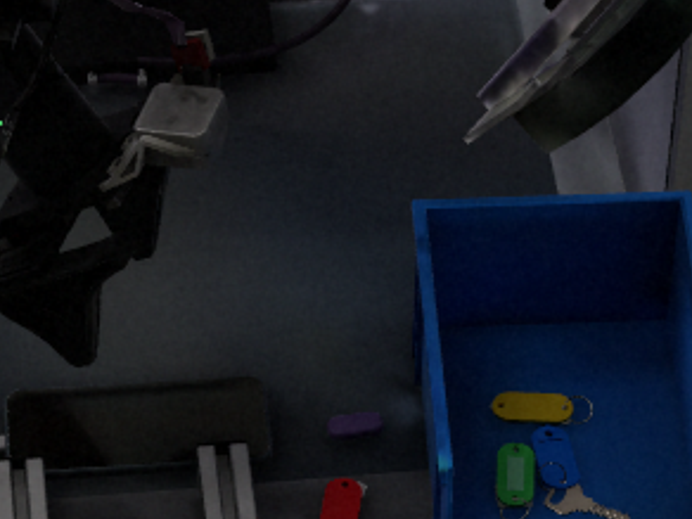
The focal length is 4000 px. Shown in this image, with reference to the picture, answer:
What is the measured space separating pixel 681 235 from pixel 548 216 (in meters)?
0.08

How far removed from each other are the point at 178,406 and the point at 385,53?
1.116 ft

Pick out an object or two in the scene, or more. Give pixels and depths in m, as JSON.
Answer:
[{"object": "blue parts bin", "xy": [624, 304], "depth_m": 2.441}, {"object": "red key tag", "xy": [337, 505], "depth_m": 2.346}, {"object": "phone", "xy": [231, 411], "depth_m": 2.390}]

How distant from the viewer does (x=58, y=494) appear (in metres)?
2.36

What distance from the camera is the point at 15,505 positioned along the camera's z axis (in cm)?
232.1

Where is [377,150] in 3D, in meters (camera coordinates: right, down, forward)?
(0.020, -0.069, 2.555)

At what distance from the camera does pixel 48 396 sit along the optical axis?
94.29 inches

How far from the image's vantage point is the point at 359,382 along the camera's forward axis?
2420 millimetres

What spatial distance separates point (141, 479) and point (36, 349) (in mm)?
123

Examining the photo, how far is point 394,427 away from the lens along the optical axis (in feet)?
7.86

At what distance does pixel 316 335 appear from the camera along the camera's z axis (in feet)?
8.02

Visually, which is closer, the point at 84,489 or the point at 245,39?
the point at 84,489

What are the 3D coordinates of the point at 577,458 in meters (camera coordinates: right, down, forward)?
(0.137, 0.118, 2.377)

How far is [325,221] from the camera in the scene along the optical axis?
251.2 cm

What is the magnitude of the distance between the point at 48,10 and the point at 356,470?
37.7 centimetres

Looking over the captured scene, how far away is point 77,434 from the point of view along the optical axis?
7.791 feet

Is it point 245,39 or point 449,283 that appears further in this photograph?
point 245,39
